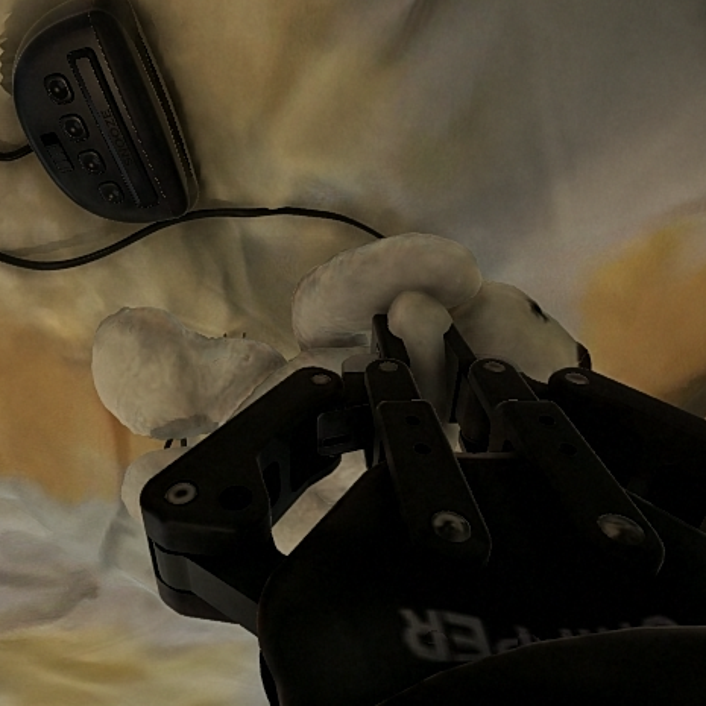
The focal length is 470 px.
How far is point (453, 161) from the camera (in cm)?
25.7
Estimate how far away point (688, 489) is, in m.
0.11
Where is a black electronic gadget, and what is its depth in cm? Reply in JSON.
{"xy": [85, 161], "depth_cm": 22.0}
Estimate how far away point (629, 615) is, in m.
0.07
